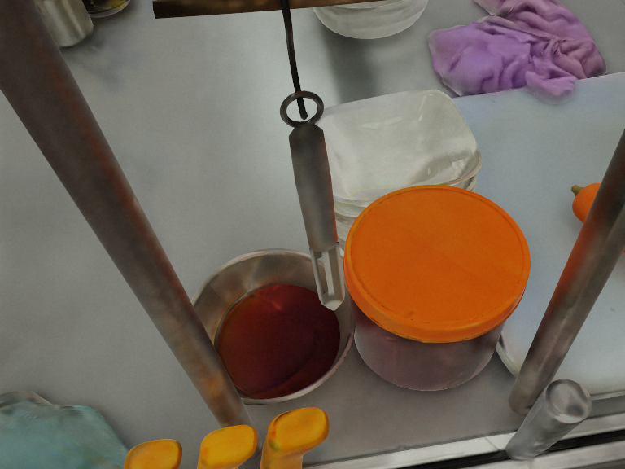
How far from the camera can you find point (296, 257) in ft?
1.822

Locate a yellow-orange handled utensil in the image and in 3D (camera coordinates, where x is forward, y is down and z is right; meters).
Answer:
(219, 450), at (0.379, 0.147, -0.063)

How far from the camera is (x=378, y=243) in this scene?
45.1 cm

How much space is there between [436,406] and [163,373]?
27.0cm

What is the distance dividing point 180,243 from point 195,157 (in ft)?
0.480

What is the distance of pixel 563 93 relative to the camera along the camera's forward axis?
2.298 ft

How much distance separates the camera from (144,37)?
3.131 feet

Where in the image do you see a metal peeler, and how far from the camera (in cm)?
(315,208), 26.6 cm

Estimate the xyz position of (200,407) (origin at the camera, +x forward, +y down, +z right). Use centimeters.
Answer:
(53.8, 16.7, -10.8)

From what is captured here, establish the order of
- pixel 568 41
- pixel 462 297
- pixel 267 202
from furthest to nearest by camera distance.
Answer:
pixel 568 41 > pixel 267 202 > pixel 462 297

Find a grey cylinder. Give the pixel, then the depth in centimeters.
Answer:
[574,401], 39.4 centimeters

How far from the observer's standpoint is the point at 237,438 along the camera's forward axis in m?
0.381

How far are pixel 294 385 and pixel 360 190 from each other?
197mm

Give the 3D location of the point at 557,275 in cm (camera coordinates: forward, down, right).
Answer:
(55.4, 4.1, 24.4)

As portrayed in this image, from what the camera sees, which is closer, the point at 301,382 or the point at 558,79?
the point at 301,382

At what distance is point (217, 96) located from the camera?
832 millimetres

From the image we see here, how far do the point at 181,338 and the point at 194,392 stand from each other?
0.244 m

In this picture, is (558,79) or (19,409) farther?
(558,79)

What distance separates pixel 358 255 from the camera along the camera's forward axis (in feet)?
1.459

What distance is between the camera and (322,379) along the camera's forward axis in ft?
1.535
